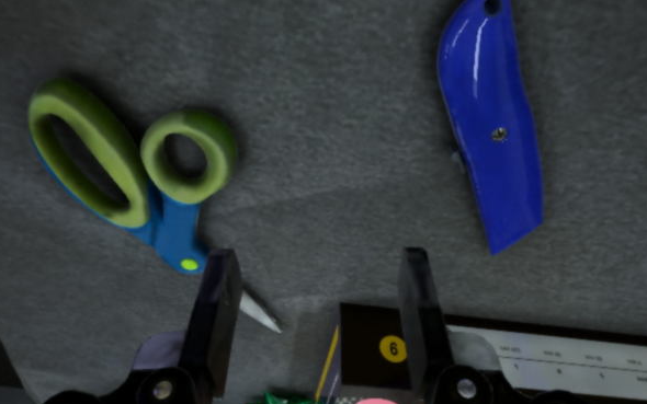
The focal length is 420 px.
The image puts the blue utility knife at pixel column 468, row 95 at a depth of 0.162 meters.
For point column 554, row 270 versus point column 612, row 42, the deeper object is point column 554, row 270.
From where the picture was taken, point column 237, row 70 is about 0.175 meters away.
